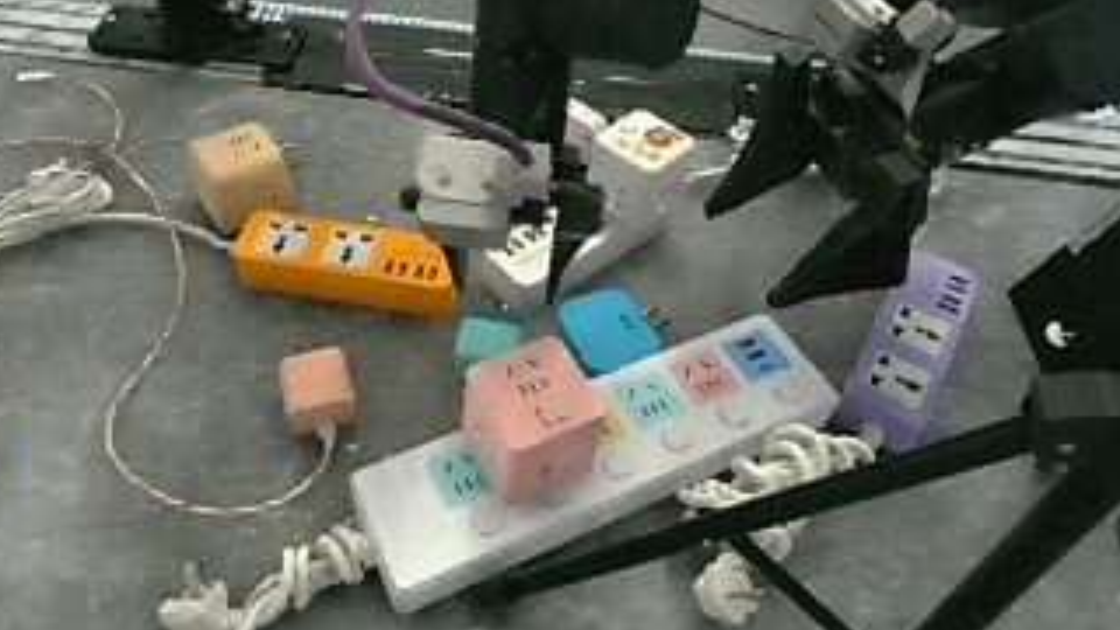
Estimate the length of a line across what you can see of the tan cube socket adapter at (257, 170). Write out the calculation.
Actual span ≈ 8.1 cm
Edge pixels: (196, 191), (296, 158)
Span in pixels = sqrt((296 - 196)^2 + (191 - 158)^2) = 105 px
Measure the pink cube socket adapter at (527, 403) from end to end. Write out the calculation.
Actual span ≈ 8.2 cm
Edge pixels: (502, 353), (566, 482)
Span in pixels = sqrt((566 - 502)^2 + (482 - 353)^2) = 144 px
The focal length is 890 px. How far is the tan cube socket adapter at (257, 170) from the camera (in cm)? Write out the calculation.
Distance = focal length * actual span / span in pixels = 890 * 8.1 / 105 = 68.7 cm
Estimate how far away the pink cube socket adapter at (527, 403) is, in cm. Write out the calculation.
Distance = focal length * actual span / span in pixels = 890 * 8.2 / 144 = 50.7 cm
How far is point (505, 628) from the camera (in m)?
0.478
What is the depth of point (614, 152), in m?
0.630
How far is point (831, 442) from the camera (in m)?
0.516
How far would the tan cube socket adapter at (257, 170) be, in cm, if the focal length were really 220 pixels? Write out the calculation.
Distance = focal length * actual span / span in pixels = 220 * 8.1 / 105 = 17.0 cm
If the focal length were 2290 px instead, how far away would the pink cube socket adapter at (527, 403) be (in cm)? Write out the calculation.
Distance = focal length * actual span / span in pixels = 2290 * 8.2 / 144 = 130.4 cm
